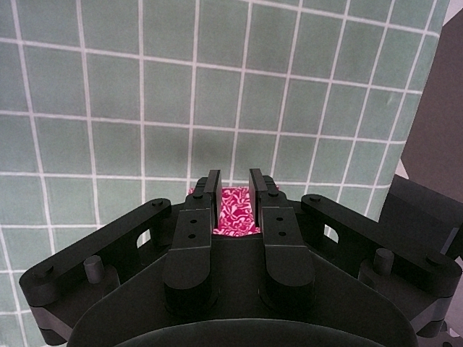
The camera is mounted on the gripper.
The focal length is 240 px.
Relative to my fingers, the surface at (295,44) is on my right.
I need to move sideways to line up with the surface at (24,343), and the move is 0.21 meters to the left.
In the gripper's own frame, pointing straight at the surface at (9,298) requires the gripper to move down.
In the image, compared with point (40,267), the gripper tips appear higher.
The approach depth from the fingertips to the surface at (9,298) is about 0.03 meters.
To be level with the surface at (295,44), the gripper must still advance 0.08 meters.
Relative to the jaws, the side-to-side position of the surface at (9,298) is 0.21 meters to the left.
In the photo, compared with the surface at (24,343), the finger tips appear higher.
